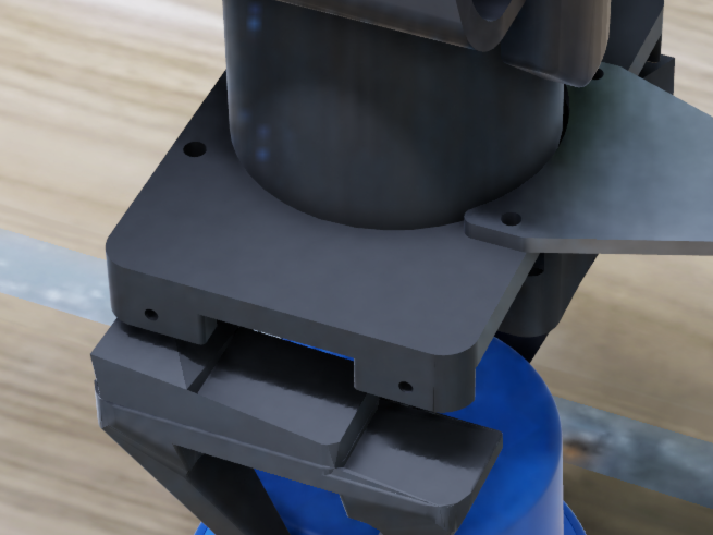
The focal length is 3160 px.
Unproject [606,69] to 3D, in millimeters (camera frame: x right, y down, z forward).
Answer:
(43, -34, 543)

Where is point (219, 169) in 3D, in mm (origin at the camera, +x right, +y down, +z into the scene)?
(-23, -16, 531)

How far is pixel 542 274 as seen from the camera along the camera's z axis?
0.530m

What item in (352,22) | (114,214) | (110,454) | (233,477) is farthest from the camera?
(114,214)

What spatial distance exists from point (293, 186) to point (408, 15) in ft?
0.184

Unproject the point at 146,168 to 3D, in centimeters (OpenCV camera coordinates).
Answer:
(-4.9, -2.3, 73.5)

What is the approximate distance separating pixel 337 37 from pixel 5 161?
0.256m

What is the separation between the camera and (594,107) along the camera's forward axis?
536mm

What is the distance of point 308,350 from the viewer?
53.0 cm

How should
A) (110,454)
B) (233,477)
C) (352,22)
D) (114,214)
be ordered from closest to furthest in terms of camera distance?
(352,22) → (233,477) → (110,454) → (114,214)

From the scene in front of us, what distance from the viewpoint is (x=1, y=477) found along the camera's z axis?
0.661 m

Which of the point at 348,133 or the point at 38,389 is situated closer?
the point at 348,133

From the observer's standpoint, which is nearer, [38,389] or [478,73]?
[478,73]

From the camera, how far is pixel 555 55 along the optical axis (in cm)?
49.8

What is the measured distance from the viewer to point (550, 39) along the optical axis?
496 millimetres

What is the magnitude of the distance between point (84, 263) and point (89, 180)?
29 mm

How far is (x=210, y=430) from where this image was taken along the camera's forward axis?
0.524 metres

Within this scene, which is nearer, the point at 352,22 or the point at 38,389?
the point at 352,22

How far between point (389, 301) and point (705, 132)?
6.5 centimetres

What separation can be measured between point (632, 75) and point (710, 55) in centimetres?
22.8

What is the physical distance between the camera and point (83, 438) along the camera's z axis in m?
0.670

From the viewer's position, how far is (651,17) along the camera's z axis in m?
0.559
